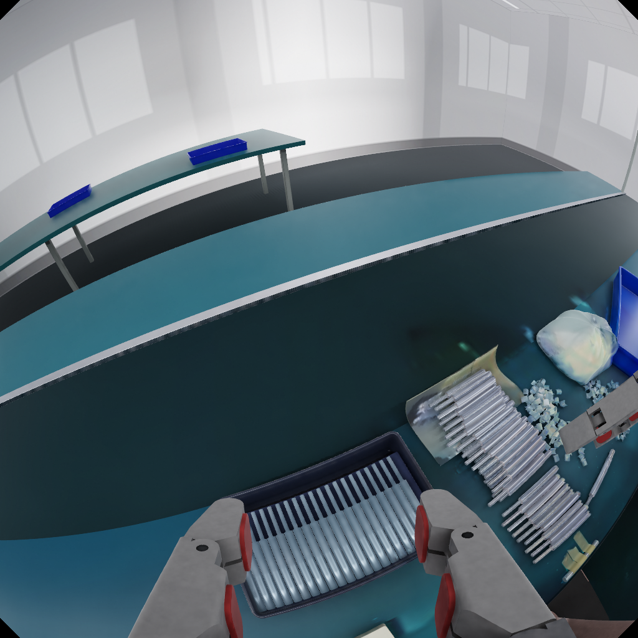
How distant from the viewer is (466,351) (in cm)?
55.1

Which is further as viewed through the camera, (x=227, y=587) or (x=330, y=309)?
(x=330, y=309)

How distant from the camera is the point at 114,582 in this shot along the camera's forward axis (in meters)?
0.261

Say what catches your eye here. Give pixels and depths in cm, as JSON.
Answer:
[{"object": "translucent tube", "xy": [535, 461], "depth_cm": 34.8}]

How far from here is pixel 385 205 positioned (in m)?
1.005

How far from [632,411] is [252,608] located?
1.575 feet

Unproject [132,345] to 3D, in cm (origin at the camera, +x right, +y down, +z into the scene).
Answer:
(-43.8, 6.2, 61.2)

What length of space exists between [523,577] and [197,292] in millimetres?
792

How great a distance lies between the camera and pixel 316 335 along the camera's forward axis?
612mm

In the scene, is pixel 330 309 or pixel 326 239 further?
pixel 326 239

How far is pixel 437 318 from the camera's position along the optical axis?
61.8 centimetres

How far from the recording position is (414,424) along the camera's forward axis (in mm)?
444

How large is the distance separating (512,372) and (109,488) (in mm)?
781

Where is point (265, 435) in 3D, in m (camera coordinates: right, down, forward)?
(-0.089, 0.191, 0.466)

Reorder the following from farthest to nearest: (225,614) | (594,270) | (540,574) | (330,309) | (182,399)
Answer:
(594,270), (330,309), (182,399), (540,574), (225,614)

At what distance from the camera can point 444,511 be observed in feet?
0.425

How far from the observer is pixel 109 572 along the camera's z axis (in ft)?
0.893

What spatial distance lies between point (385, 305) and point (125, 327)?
64.6 cm
